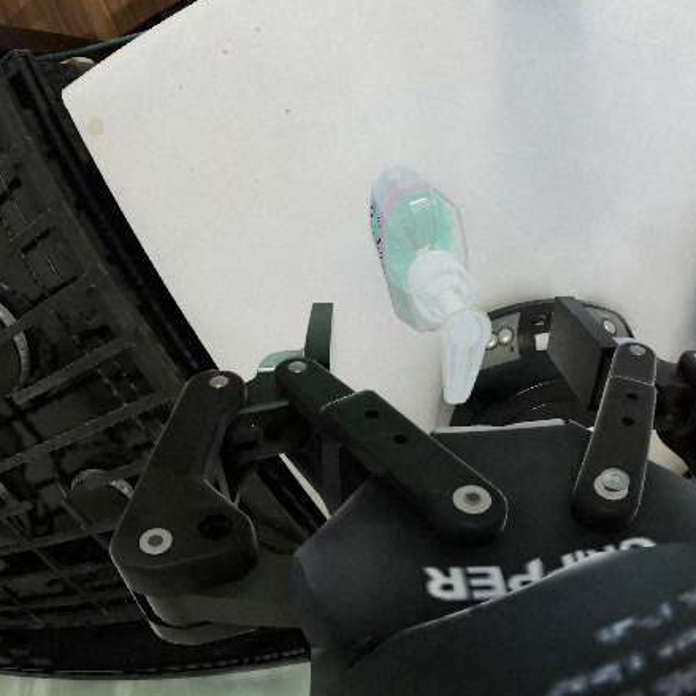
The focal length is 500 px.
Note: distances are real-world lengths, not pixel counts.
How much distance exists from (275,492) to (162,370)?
172 millimetres

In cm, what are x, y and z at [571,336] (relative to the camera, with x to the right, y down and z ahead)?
(7.0, -0.2, 14.5)

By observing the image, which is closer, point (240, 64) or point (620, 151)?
point (240, 64)

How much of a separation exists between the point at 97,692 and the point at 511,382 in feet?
1.86

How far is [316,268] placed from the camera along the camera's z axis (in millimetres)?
343

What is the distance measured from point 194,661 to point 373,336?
0.42 meters

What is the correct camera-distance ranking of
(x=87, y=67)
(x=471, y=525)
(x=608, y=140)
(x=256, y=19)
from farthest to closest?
(x=87, y=67)
(x=608, y=140)
(x=256, y=19)
(x=471, y=525)

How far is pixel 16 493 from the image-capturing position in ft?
1.60

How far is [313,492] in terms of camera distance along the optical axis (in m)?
0.45

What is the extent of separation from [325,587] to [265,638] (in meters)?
0.49

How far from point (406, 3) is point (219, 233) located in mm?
200

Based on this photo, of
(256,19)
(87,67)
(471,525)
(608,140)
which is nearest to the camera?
(471,525)

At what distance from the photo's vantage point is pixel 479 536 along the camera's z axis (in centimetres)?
7.0

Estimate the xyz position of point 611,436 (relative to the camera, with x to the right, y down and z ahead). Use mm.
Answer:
(49, 18, 84)

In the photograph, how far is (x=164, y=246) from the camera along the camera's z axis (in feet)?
1.09

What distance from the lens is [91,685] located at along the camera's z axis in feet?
1.47

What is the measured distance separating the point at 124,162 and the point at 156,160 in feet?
0.08

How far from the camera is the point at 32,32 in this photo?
0.56 metres

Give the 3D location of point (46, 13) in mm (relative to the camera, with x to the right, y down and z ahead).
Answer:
(-798, -849, 915)

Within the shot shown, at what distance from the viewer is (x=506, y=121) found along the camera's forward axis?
0.973 ft

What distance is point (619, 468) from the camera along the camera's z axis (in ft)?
0.25

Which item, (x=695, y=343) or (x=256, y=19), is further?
(x=695, y=343)

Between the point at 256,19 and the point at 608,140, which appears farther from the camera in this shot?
the point at 608,140
